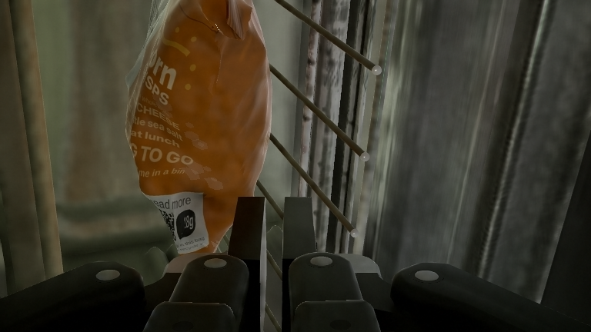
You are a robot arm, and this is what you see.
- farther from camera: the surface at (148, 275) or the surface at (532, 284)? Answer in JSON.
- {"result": "surface at (148, 275)"}
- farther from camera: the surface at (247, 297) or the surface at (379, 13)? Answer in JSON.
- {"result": "surface at (379, 13)"}
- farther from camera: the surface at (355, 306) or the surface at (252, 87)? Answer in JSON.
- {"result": "surface at (252, 87)"}
